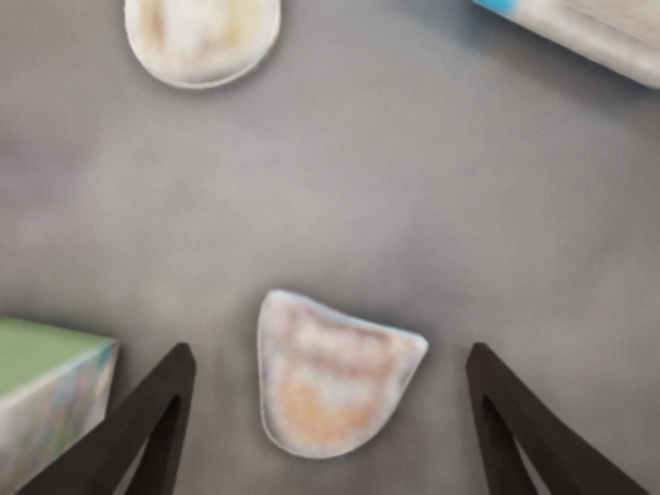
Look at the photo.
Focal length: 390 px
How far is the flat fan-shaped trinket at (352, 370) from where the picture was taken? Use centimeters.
14.9 cm
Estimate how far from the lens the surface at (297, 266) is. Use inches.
5.9 in
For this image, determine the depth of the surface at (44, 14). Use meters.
0.144 m
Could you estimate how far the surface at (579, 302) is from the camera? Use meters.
0.150 m
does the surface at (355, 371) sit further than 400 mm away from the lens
No
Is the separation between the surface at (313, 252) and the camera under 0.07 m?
No
